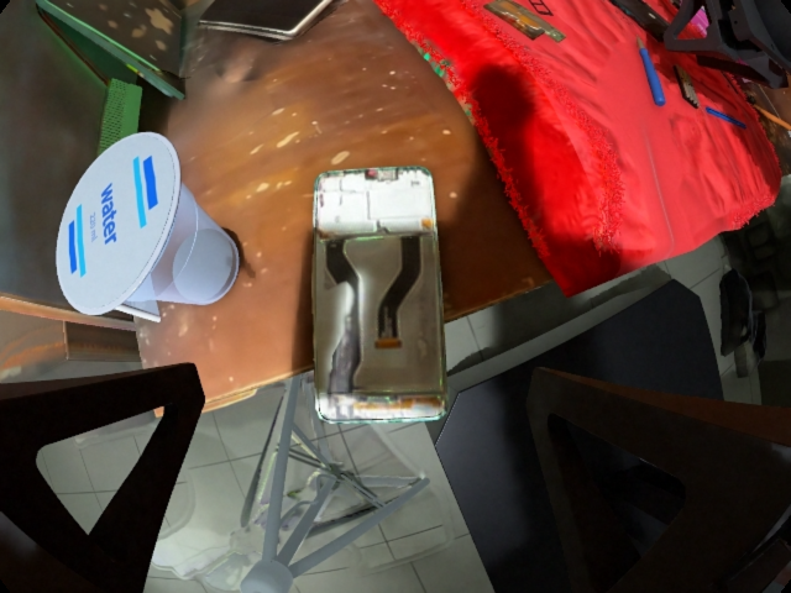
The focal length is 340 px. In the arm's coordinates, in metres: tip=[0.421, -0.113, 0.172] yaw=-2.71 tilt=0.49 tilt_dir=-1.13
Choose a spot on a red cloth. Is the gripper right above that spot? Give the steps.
Red cloth: at (582, 111)
Going straight down, the gripper lands at: (375, 372)
Gap right in the image ≈ 0.133 m
Gap up in the image ≈ 0.159 m
Image right, in the arm's axes = (cos(yaw), sin(yaw)) = (cos(-2.71), sin(-2.71)) = (-0.908, -0.418)
Image up, in the arm's axes = (-sin(yaw), cos(yaw)) = (0.418, -0.908)
Move = gap right * image right + gap up * image up = 0.133 * (-0.908, -0.418) + 0.159 * (0.418, -0.908) = (-0.054, -0.200) m
Target = tip + move = (0.421, -0.113) + (-0.054, -0.200) = (0.367, -0.313) m
Length of the move = sqrt((-0.054)^2 + (-0.200)^2) = 0.207 m
Lined up (within 0.02 m)? 0.207 >= 0.02, so no
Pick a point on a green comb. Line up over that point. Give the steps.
Green comb: at (135, 92)
Going straight down, the gripper lands at: (375, 372)
Gap right in the image ≈ -0.238 m
Gap up in the image ≈ 0.236 m
Image right, in the arm's axes = (cos(yaw), sin(yaw)) = (cos(-2.71), sin(-2.71)) = (-0.908, -0.418)
Image up, in the arm's axes = (-sin(yaw), cos(yaw)) = (0.418, -0.908)
Move = gap right * image right + gap up * image up = -0.238 * (-0.908, -0.418) + 0.236 * (0.418, -0.908) = (0.315, -0.115) m
Target = tip + move = (0.421, -0.113) + (0.315, -0.115) = (0.736, -0.228) m
Length of the move = sqrt(0.315^2 + (-0.115)^2) = 0.335 m
Lined up to begin with (within 0.02 m)? 0.335 >= 0.02, so no
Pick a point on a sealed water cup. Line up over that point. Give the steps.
Sealed water cup: at (184, 251)
Going straight down, the gripper lands at: (375, 372)
Gap right in the image ≈ -0.077 m
Gap up in the image ≈ 0.049 m
Image right, in the arm's axes = (cos(yaw), sin(yaw)) = (cos(-2.71), sin(-2.71)) = (-0.908, -0.418)
Image up, in the arm's axes = (-sin(yaw), cos(yaw)) = (0.418, -0.908)
Move = gap right * image right + gap up * image up = -0.077 * (-0.908, -0.418) + 0.049 * (0.418, -0.908) = (0.090, -0.012) m
Target = tip + move = (0.421, -0.113) + (0.090, -0.012) = (0.511, -0.125) m
Length of the move = sqrt(0.090^2 + (-0.012)^2) = 0.091 m
Lined up to begin with (within 0.02 m)? 0.091 >= 0.02, so no
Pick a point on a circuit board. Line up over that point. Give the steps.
Circuit board: at (523, 22)
Going straight down, the gripper lands at: (375, 372)
Gap right in the image ≈ 0.113 m
Gap up in the image ≈ 0.260 m
Image right, in the arm's axes = (cos(yaw), sin(yaw)) = (cos(-2.71), sin(-2.71)) = (-0.908, -0.418)
Image up, in the arm's axes = (-sin(yaw), cos(yaw)) = (0.418, -0.908)
Move = gap right * image right + gap up * image up = 0.113 * (-0.908, -0.418) + 0.260 * (0.418, -0.908) = (0.006, -0.283) m
Target = tip + move = (0.421, -0.113) + (0.006, -0.283) = (0.427, -0.396) m
Length of the move = sqrt(0.006^2 + (-0.283)^2) = 0.283 m
Lined up to begin with (within 0.02 m)? 0.283 >= 0.02, so no
